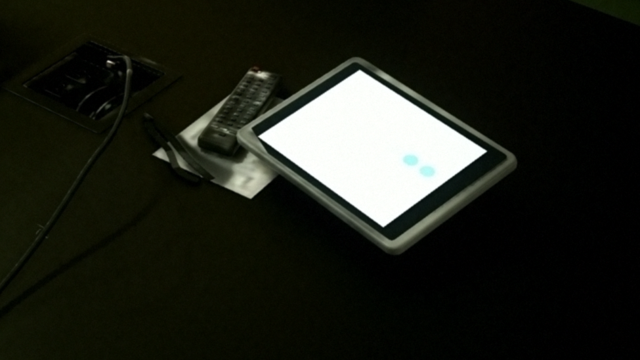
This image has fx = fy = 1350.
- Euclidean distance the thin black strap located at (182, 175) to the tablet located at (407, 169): 0.8 feet.
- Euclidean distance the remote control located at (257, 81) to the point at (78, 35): 0.9 feet.
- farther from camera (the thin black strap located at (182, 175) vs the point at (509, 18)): The point at (509, 18).
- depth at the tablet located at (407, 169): 4.9 feet.
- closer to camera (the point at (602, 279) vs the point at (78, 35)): The point at (602, 279).
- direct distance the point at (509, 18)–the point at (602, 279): 1.8 feet.
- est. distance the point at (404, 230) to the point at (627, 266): 0.9 feet.
